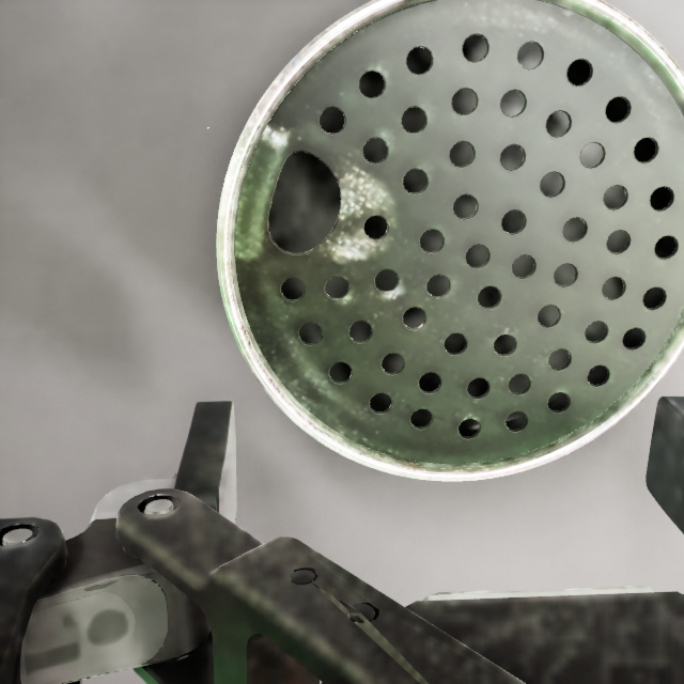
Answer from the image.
Is the point at column 16, row 602 located more distant from the camera compared to the point at column 133, row 393? (Y/N)

N

Find the distance between the point at column 288, row 336 and the camera. (in cm) Just the number.

14.0

Along the viewing direction, how far away is the point at column 630, row 5 in cm? Just the number.

15.8

Which one is farther, camera-wise: the point at column 432, row 599 or the point at column 522, row 325?

point at column 522, row 325

What's the camera depth reading for the point at column 610, row 390 in cm? Just the number.

14.8

Can you estimate how far the point at column 610, row 390 is from the point at column 522, row 325 in cm? Just the number.

2.3

